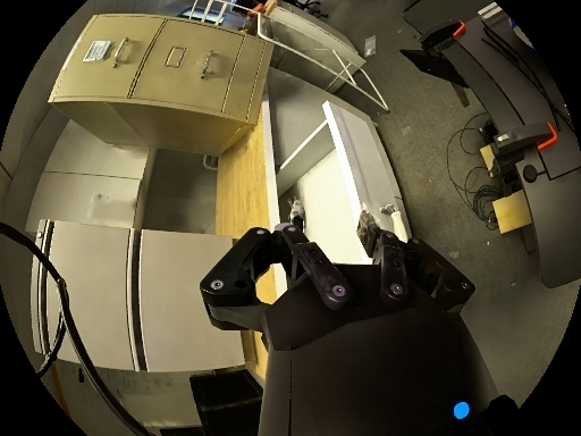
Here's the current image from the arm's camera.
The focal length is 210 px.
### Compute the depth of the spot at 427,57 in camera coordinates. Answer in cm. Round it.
Depth: 24 centimetres.

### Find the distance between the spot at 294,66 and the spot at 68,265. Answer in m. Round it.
Roughly 1.83 metres in a straight line.

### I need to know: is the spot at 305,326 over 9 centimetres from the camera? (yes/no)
No

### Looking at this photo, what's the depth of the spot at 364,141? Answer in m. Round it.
About 0.39 metres from the camera.

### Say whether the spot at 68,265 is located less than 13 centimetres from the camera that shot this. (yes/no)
No

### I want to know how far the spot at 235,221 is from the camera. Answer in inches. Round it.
29 inches from the camera.

